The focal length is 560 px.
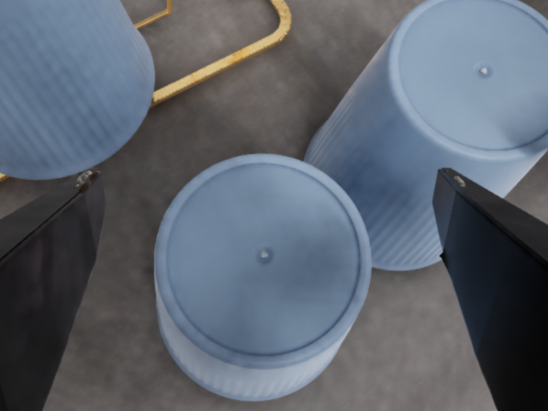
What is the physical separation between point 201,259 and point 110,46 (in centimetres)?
8.7

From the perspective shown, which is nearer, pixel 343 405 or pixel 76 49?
pixel 76 49

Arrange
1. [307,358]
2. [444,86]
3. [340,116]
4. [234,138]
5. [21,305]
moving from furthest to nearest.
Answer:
[234,138] > [340,116] > [444,86] > [307,358] > [21,305]

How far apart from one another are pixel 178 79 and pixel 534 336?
220 millimetres

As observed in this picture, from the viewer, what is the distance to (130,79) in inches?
8.12

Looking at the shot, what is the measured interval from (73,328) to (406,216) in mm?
147

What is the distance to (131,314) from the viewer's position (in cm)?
24.4

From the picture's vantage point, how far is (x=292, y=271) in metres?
0.146

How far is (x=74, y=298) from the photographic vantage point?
0.369 ft

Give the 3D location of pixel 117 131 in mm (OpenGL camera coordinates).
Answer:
(-60, 28, -213)

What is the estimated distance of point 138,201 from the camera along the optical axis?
0.258 meters

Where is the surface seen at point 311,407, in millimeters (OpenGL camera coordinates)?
(16, -84, -239)

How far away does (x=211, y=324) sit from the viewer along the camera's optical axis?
141 millimetres

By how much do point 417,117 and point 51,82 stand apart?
0.111 m

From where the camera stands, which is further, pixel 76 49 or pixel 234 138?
pixel 234 138

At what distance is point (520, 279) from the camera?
95 mm

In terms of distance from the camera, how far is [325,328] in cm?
14.3
